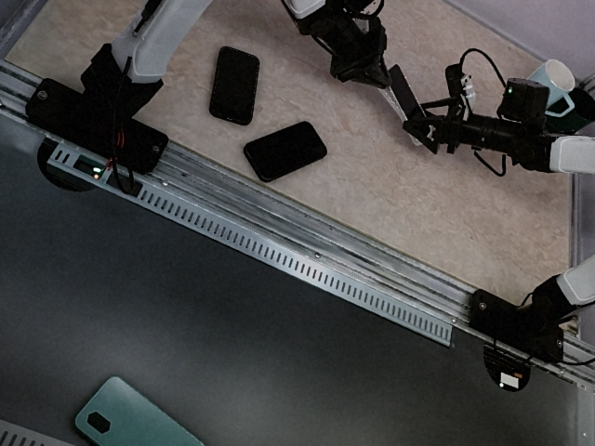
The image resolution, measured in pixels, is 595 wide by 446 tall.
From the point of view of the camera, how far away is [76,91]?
2.881ft

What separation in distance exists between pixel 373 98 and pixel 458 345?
506mm

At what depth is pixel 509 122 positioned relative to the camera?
100.7cm

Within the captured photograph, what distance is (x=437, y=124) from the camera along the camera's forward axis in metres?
1.010

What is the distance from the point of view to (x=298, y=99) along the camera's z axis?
42.68 inches

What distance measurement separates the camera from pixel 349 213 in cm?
102.7

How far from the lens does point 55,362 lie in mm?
737

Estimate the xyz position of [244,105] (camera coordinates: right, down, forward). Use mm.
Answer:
(-93, -204, 1011)

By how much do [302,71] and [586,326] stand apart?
0.781 metres

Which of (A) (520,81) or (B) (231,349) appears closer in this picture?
(B) (231,349)

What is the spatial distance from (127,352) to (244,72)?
53.1 centimetres

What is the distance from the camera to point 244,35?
43.02 inches

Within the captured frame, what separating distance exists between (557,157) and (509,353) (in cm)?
37.1

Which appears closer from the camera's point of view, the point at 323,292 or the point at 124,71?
the point at 124,71

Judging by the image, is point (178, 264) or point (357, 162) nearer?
point (178, 264)

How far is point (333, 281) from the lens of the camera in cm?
95.7

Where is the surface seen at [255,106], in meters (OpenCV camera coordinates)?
(-0.075, -0.208, 1.036)
